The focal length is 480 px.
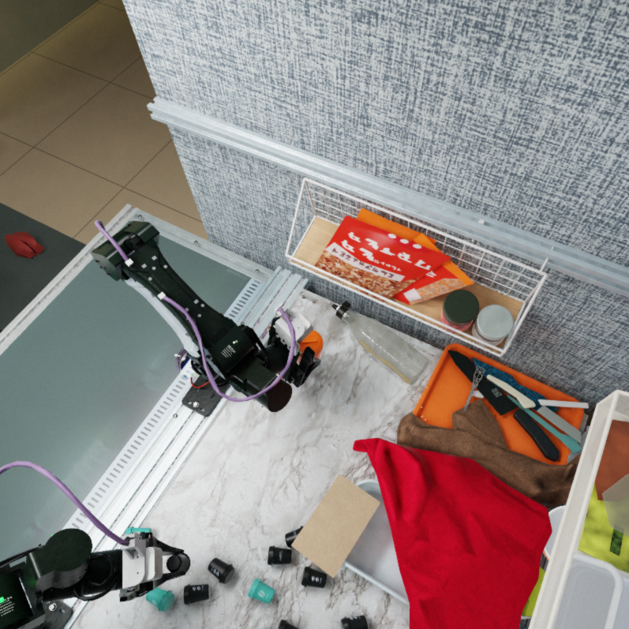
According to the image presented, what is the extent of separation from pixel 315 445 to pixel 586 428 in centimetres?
57.9

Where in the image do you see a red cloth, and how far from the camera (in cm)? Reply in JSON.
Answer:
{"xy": [492, 571], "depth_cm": 78.7}

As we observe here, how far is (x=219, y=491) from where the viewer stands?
957mm

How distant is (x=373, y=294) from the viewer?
89.6 centimetres

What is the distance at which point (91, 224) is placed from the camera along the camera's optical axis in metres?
2.347

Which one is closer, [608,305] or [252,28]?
[252,28]

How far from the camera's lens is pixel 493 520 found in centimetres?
83.0

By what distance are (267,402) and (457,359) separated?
18.73 inches

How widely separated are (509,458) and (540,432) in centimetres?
9.5

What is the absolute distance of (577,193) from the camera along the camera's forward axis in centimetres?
66.9

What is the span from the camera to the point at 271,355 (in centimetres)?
90.2

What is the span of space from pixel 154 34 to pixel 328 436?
0.796m

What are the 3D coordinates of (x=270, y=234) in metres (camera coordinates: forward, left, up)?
(1.146, 0.102, 0.186)

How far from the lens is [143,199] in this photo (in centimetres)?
241.8

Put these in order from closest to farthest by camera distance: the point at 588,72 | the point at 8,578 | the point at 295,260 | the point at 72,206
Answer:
1. the point at 588,72
2. the point at 8,578
3. the point at 295,260
4. the point at 72,206

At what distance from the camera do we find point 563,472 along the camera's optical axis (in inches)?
35.32

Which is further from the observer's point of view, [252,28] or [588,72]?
[252,28]

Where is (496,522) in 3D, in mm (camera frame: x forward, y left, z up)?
(828, -325, -373)
